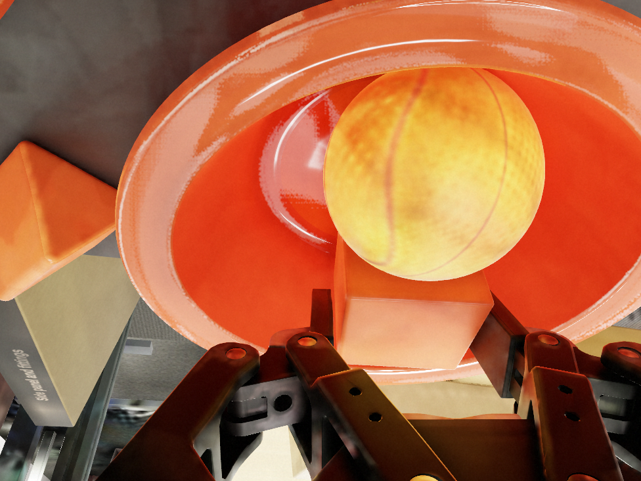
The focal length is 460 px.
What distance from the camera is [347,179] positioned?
117mm

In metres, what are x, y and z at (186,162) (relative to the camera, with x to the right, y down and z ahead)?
(-0.031, -0.018, 0.109)

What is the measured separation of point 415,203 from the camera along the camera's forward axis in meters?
0.108

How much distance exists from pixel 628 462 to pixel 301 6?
0.149 meters

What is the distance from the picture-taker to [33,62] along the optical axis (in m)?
0.143

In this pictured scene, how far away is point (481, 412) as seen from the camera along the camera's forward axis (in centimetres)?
26.3

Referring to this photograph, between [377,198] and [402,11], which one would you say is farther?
[377,198]

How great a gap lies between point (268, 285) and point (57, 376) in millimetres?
431

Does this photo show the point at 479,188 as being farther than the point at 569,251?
No

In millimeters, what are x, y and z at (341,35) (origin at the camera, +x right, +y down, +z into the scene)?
(4, -38, 85)

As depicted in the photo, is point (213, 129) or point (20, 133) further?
point (20, 133)

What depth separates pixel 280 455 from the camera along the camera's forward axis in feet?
1.264

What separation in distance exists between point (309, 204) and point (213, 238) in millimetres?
45

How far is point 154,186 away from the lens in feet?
0.374

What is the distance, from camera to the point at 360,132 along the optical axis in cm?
11.5

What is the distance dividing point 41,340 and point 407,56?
18.43 inches

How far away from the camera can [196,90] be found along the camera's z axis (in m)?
0.094
